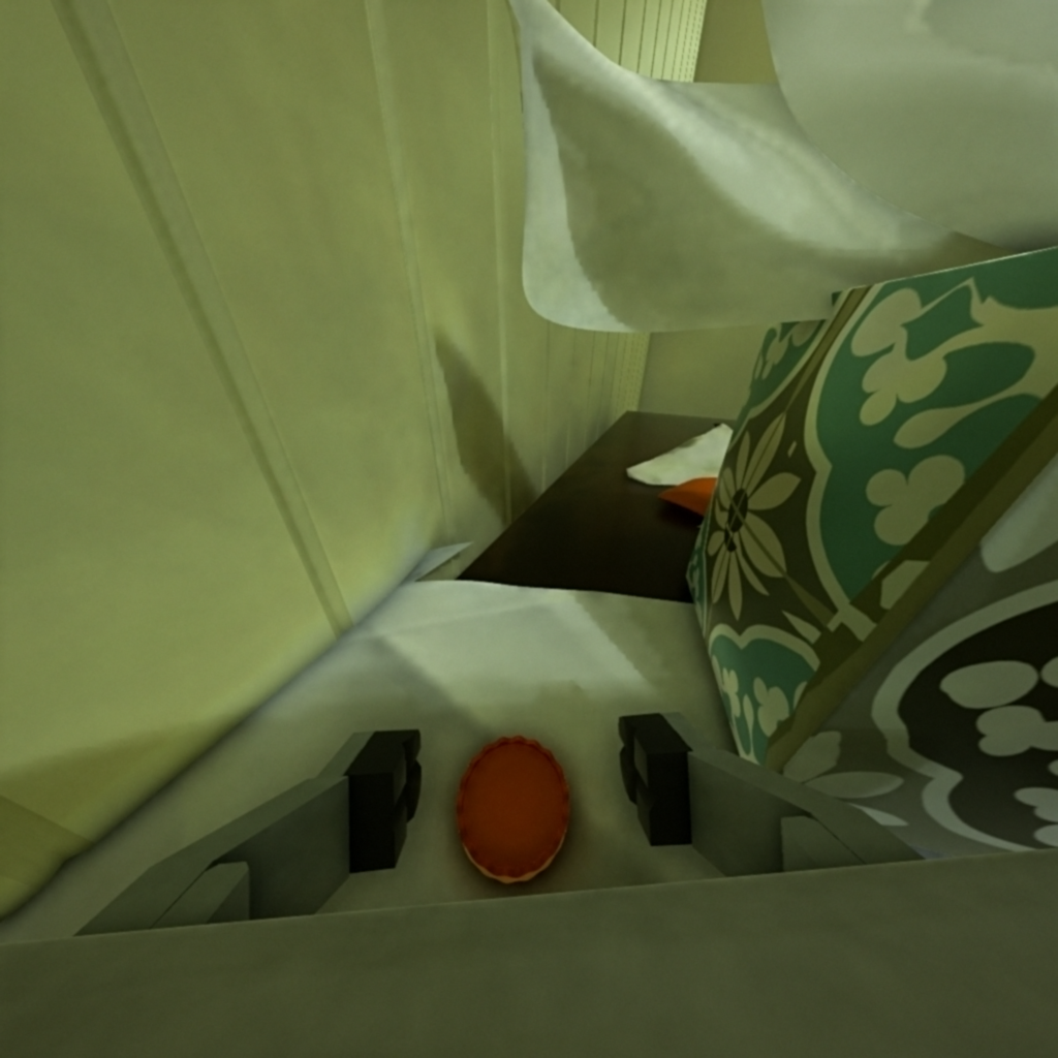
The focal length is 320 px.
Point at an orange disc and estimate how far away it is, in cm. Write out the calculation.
Pixel: (522, 804)
Opposite edges: (456, 809), (569, 809)
Apparent size = 569 - 456 = 113 px
Physical size ≈ 3.1 cm
Distance from the camera = focal length · physical size / apparent size = 320 · 3.1 / 113 = 8.8 cm
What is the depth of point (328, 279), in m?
0.11
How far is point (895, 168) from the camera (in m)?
0.05
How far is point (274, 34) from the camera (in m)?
0.09
